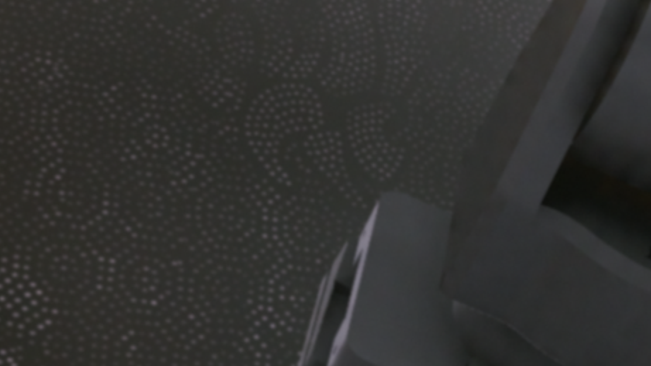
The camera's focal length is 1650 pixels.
Q: At what distance from the camera does the spot at (627, 239) appear?
A: 0.336 metres
Q: At what distance from the camera does the spot at (541, 320) appear?
A: 0.343 metres
Q: At what distance from the camera does the spot at (535, 40) appear?
A: 0.359 metres
